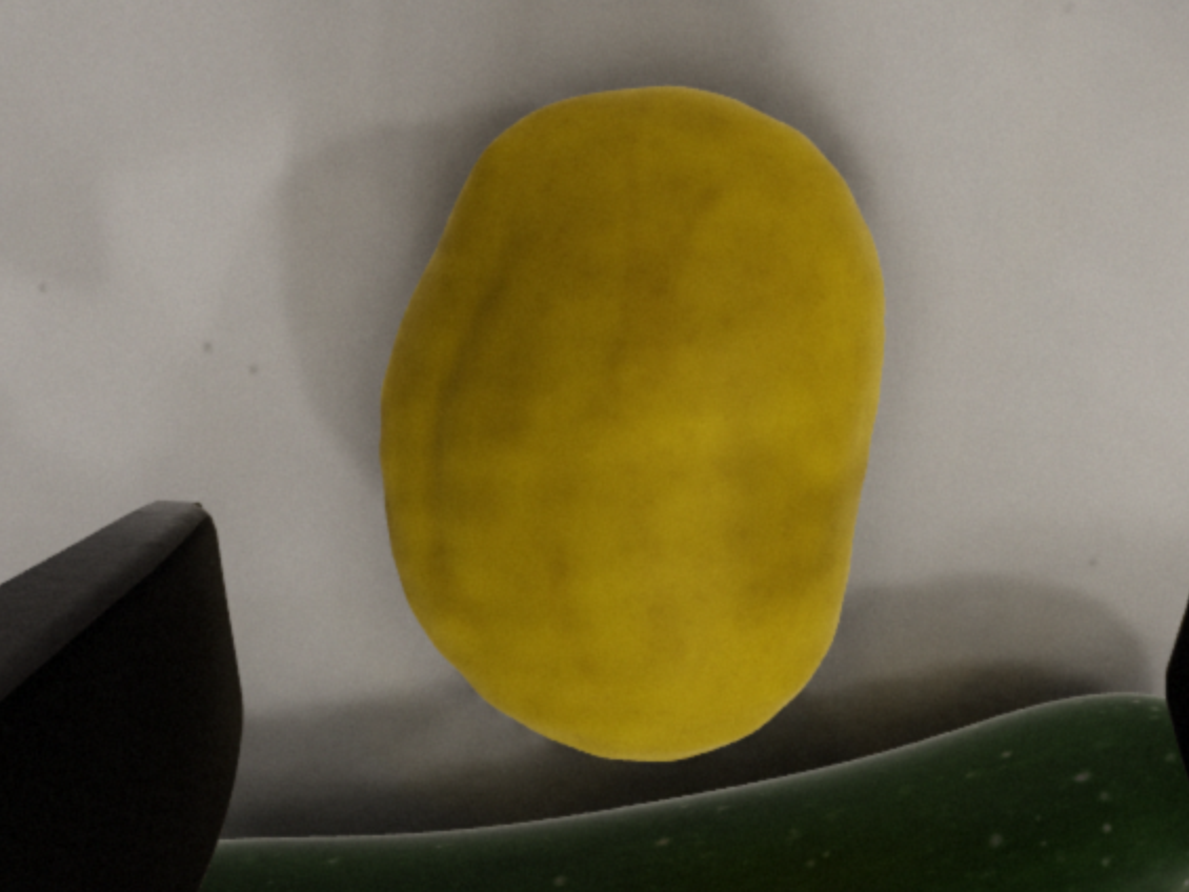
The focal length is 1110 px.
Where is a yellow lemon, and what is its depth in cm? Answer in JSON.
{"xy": [642, 379], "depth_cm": 8.2}
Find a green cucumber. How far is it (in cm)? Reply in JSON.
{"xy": [969, 840], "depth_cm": 10.7}
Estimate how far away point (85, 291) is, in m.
0.14
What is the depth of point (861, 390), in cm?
9.1
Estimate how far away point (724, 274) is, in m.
0.08
